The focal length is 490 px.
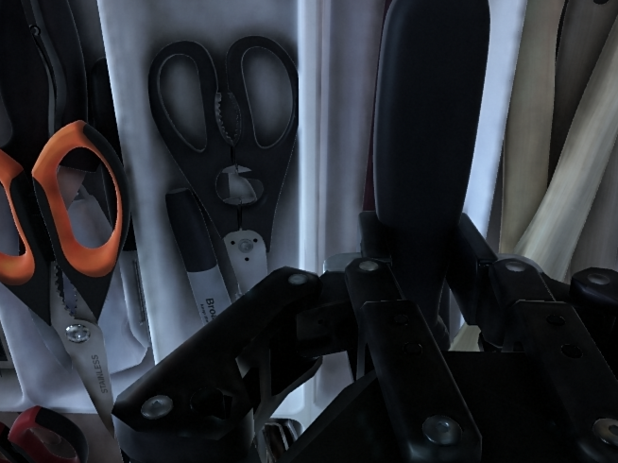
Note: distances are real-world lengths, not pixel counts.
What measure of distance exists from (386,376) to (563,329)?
38mm

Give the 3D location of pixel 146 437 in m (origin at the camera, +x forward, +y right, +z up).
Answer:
(0.080, -0.026, -0.033)

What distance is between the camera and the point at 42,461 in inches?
13.90

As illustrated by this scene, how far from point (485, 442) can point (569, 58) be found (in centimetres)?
24.3

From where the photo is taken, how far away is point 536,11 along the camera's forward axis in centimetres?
24.1

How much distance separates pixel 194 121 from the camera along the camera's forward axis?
0.940ft

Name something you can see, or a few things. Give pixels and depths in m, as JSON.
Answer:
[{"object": "red handled scissors", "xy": [28, 456], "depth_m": 0.344}, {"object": "orange handled scissors", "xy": [86, 335], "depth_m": 0.290}, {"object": "black handled knife", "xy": [452, 67], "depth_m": 0.131}, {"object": "black-handled scissors", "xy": [250, 261], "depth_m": 0.307}, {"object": "wooden utensil", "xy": [566, 188], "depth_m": 0.258}]

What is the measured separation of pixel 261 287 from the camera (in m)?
0.118

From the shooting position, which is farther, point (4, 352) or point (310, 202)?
point (4, 352)

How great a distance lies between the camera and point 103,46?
271 millimetres

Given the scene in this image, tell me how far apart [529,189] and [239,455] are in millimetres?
235

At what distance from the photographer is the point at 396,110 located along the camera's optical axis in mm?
137

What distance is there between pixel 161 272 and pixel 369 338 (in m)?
0.228

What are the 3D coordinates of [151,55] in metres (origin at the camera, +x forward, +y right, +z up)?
(0.267, -0.086, 0.096)

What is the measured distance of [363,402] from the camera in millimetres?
87

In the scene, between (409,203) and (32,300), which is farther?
(32,300)

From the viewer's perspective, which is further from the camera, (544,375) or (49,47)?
(49,47)

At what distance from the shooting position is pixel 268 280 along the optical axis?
4.76 inches
